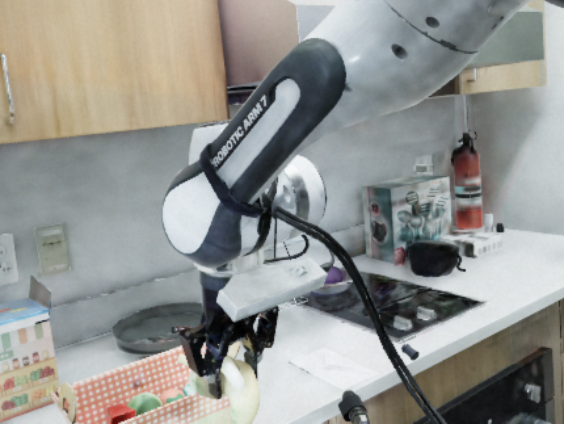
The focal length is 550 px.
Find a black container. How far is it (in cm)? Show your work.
Location: (445, 259)
Edges: (407, 258), (461, 258)
Apparent span = 461 - 407 = 54 px
Actual span ~ 14.9 cm
Depth = focal length * actual span / apparent span = 550 * 14.9 / 54 = 151.8 cm
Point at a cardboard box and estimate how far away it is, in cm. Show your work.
Location: (420, 197)
Edges: (364, 221), (451, 215)
Apparent span = sqrt((451 - 364)**2 + (221 - 215)**2) = 87 px
Actual span ~ 28.4 cm
Depth = focal length * actual span / apparent span = 550 * 28.4 / 87 = 179.5 cm
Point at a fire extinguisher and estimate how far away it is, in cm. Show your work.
Location: (463, 156)
Edges: (464, 132), (469, 229)
Apparent span = sqrt((469 - 464)**2 + (229 - 132)**2) = 97 px
Actual span ~ 35.9 cm
Depth = focal length * actual span / apparent span = 550 * 35.9 / 97 = 203.6 cm
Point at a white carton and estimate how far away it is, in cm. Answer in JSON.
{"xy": [475, 248], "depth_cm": 166.3}
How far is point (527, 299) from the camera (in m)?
1.297
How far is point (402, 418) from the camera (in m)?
1.074
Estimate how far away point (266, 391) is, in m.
0.994
